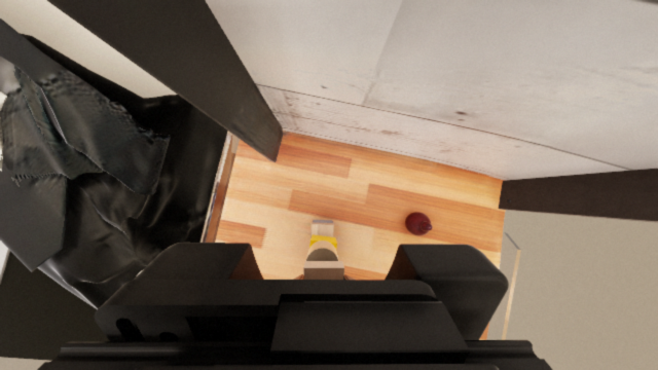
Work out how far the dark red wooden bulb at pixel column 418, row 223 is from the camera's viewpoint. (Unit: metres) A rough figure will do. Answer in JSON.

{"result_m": 0.26}

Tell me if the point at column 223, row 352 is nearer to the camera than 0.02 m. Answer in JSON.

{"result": false}

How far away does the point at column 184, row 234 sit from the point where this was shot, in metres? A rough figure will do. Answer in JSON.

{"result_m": 0.39}

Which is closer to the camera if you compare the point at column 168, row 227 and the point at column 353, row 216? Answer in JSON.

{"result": "point at column 353, row 216"}

